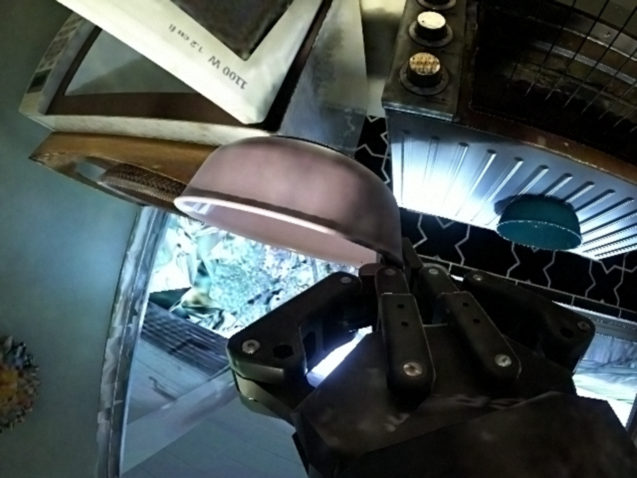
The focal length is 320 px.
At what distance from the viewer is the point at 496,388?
0.224 feet

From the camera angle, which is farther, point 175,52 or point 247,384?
point 175,52

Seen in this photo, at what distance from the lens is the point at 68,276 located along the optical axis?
657mm

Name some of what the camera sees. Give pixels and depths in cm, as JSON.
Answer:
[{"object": "blue bowl", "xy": [558, 221], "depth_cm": 27.6}, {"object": "pink bowl", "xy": [268, 178], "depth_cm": 10.8}]

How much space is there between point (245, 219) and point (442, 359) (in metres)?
0.15

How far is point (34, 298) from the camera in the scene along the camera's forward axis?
0.56 meters

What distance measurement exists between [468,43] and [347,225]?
282 millimetres

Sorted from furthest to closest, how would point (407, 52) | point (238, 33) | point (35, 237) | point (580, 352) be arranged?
point (35, 237) → point (407, 52) → point (238, 33) → point (580, 352)

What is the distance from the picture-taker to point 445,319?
9.8 cm

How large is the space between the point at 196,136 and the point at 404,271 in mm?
278

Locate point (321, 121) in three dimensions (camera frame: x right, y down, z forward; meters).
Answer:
(0.004, -0.142, 0.374)

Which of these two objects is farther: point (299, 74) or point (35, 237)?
point (35, 237)

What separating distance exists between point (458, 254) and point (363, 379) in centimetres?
62.3

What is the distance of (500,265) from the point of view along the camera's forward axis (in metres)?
0.61

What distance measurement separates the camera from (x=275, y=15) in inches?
8.78

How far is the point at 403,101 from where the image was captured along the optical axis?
252mm

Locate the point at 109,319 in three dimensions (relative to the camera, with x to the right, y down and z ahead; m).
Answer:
(-0.641, 0.246, 0.825)

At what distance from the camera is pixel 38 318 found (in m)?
0.57
